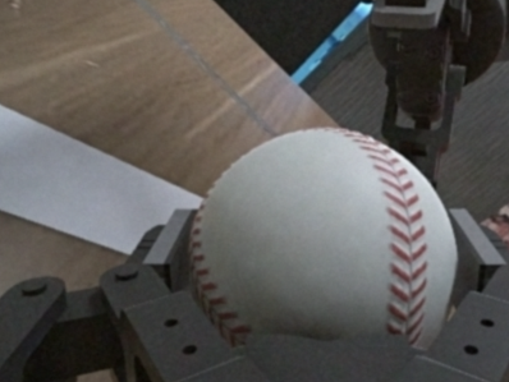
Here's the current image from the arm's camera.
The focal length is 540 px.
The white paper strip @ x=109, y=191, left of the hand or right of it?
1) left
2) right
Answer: 1
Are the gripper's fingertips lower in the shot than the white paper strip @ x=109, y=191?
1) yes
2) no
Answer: 1
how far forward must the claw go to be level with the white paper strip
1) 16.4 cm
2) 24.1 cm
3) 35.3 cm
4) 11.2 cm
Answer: 1
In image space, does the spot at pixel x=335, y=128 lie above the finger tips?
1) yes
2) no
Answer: 1
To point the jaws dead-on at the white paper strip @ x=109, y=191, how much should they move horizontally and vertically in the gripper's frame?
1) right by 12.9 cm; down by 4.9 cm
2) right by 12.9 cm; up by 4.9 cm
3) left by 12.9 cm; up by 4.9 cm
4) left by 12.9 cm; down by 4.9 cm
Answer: 4
